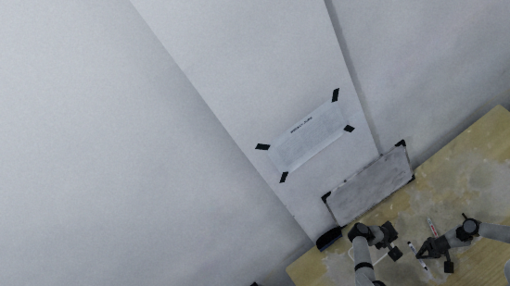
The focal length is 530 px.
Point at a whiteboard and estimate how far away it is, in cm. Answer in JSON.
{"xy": [372, 180], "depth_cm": 219.3}
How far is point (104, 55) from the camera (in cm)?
123.4
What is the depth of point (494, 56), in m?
2.243
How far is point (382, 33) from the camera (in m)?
1.740
